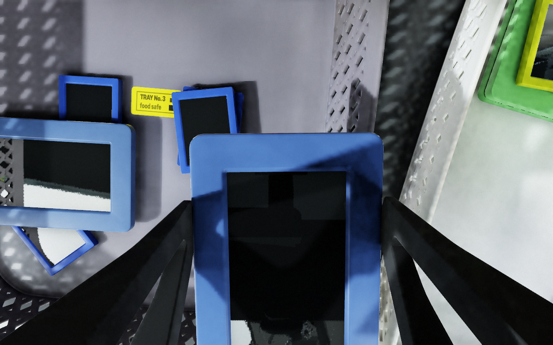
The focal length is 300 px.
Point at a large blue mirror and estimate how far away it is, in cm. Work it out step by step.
Position in the image: (40, 176)
Endpoints: (64, 228), (70, 120)
Size in the image = √((70 - 64)² + (228 - 120)²) = 108 px
Actual size ≈ 7.4 cm
Distance = focal length × actual size / size in the image = 300 × 7.4 / 108 = 20.6 cm
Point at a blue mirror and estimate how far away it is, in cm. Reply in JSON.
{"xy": [239, 106], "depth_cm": 20.3}
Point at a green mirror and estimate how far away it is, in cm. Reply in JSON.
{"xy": [538, 100], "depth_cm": 19.3}
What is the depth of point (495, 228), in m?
0.217
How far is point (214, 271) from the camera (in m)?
0.118
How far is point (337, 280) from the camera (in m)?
0.120
